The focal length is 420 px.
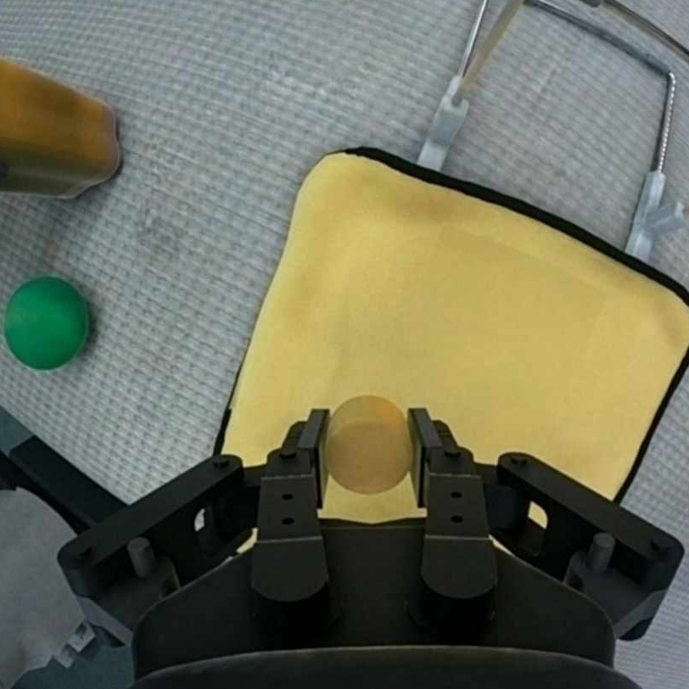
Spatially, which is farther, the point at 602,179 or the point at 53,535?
the point at 53,535

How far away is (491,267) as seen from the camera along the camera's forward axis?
0.231m

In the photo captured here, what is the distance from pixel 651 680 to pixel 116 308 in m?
0.700

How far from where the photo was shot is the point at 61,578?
0.251 m

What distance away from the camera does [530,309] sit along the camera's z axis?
9.20 inches

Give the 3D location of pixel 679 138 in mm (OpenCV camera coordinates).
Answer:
(229, -151, 204)

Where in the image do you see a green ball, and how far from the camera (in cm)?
(45, 322), 20.9 cm

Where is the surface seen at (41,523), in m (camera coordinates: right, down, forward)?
(-0.254, 0.141, 0.263)

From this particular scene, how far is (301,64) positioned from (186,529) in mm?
253

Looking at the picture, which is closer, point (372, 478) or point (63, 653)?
point (372, 478)

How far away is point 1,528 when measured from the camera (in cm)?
23.7

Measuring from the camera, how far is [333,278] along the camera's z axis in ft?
0.786

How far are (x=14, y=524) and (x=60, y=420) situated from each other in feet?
0.327

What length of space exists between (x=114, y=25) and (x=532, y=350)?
37.4 cm

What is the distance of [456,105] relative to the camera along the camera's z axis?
17.8 cm

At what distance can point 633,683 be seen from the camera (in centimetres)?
2.4

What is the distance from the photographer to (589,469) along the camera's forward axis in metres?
0.250

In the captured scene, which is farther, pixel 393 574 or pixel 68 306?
pixel 68 306
